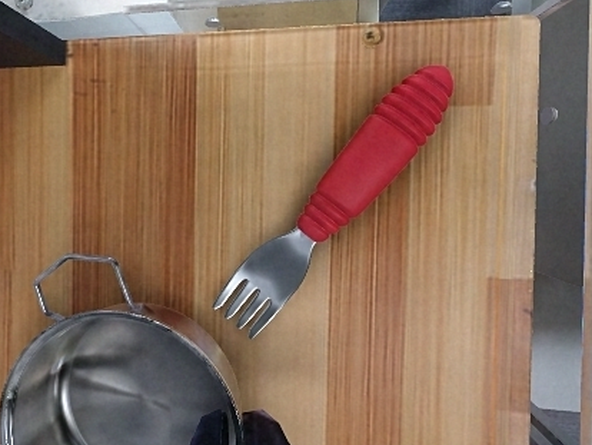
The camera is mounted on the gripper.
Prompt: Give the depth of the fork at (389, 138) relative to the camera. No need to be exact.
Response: around 14 cm

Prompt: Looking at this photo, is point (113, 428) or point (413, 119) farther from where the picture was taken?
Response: point (113, 428)

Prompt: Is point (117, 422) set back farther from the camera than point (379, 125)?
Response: yes

